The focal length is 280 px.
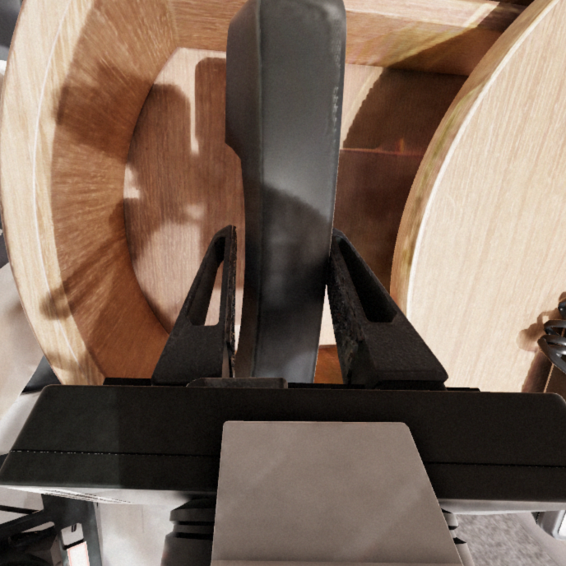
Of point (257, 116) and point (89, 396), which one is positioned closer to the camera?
point (89, 396)

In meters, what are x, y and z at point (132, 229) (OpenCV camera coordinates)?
(-0.125, -0.046, 0.206)

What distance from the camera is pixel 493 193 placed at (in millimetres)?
162

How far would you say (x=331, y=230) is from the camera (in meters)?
0.103

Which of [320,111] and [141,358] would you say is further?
[141,358]

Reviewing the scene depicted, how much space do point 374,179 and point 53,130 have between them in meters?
0.227

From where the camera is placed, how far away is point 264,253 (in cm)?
9.7

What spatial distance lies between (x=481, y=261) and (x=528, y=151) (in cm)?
6.1

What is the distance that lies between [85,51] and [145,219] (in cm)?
12.3

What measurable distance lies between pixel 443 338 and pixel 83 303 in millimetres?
213

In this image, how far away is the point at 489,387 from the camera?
21.8 centimetres

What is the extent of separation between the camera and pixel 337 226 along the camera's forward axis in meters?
0.251

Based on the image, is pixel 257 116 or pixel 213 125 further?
pixel 213 125

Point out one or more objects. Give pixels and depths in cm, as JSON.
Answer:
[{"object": "black telephone handset", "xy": [285, 280], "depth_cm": 10.2}]

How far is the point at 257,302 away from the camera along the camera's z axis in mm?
103

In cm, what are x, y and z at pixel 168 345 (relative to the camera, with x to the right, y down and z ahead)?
(-3.1, 1.6, 7.1)

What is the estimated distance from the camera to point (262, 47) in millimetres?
82

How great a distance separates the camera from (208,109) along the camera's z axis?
0.191 m
